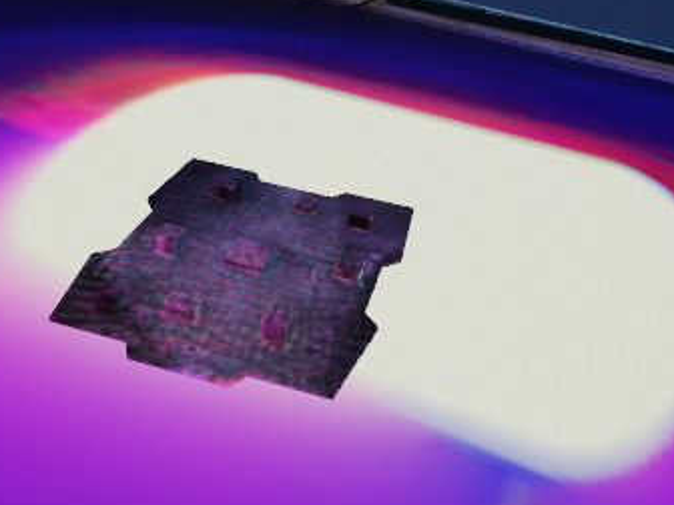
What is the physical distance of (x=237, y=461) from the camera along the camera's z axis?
18.0 cm

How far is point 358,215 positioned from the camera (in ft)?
0.898

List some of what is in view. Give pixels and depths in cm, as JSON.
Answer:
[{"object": "circuit board", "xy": [227, 285], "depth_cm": 23.7}]

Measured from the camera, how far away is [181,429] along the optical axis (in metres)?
0.186

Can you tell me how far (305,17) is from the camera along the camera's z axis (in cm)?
50.1

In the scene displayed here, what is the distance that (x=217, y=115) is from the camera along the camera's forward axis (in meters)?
0.352

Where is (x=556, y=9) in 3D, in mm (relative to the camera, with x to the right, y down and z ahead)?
(72, -80, 232)

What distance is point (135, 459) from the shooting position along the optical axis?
17.7 cm

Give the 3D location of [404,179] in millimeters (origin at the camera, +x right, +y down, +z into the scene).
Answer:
(30, -33, 317)

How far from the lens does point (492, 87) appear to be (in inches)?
16.72

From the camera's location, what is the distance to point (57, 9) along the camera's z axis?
0.460 meters
